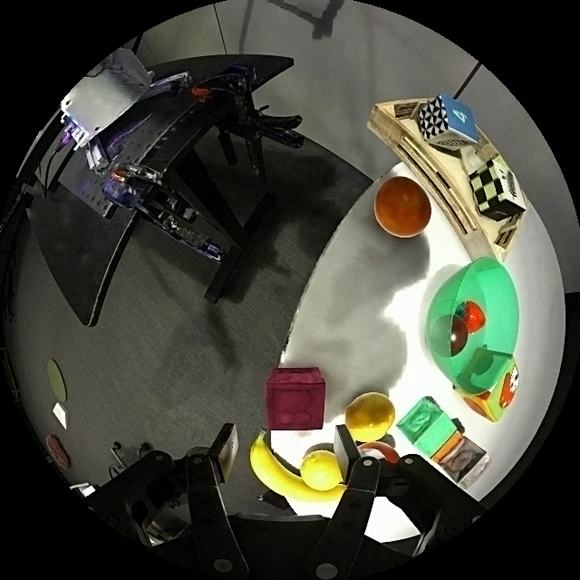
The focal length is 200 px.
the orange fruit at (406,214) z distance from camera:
17.5 centimetres
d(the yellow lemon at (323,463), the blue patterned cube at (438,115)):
52.5 centimetres
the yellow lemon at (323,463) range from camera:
17.2 centimetres
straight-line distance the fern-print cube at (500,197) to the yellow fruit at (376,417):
35.8 centimetres
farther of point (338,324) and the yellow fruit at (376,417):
point (338,324)
